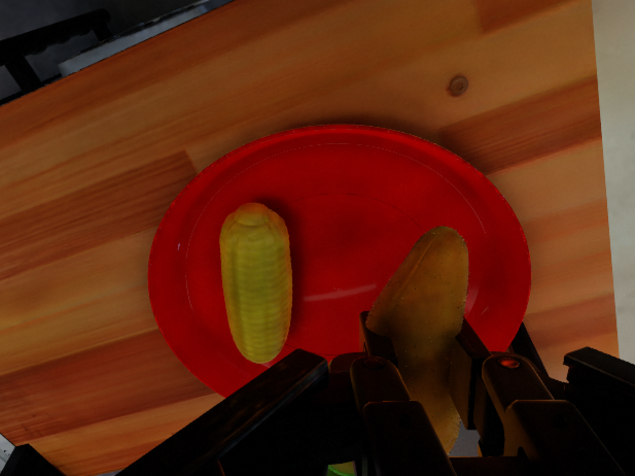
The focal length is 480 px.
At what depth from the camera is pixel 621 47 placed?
72.8 cm

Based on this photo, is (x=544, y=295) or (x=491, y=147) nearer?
(x=491, y=147)

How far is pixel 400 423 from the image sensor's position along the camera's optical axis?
0.089 m

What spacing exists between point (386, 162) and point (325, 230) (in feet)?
0.144

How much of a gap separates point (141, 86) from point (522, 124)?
162 mm

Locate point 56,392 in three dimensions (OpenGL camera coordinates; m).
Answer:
(-0.166, -0.098, -0.303)

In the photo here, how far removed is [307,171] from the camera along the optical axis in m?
0.216

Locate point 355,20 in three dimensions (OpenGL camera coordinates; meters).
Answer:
(0.015, 0.084, -0.184)

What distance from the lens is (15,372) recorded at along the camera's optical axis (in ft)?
0.964

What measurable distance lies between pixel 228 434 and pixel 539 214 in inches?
7.54

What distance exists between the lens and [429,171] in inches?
8.44

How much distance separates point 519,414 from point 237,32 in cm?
16.4

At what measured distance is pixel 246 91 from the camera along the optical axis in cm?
19.9

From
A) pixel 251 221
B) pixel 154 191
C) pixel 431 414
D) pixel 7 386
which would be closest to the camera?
pixel 431 414

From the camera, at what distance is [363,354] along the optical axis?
0.136 m

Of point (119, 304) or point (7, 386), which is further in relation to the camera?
point (7, 386)

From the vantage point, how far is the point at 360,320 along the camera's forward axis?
157mm

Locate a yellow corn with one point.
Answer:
[267,272]
